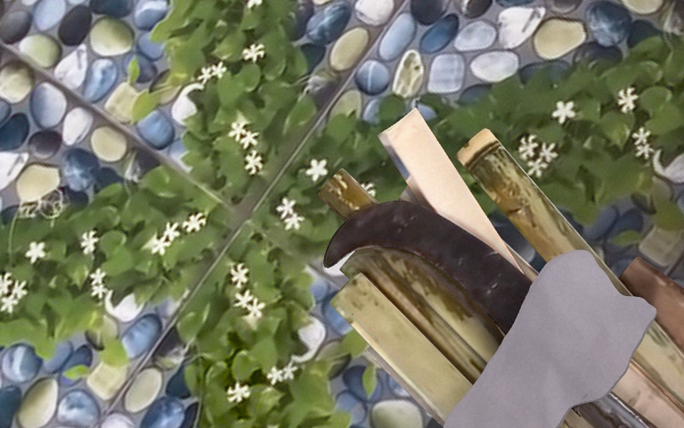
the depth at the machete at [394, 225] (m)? 2.09
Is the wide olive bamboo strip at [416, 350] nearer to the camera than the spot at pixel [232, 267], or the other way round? wide olive bamboo strip at [416, 350]
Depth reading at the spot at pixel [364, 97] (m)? 2.49
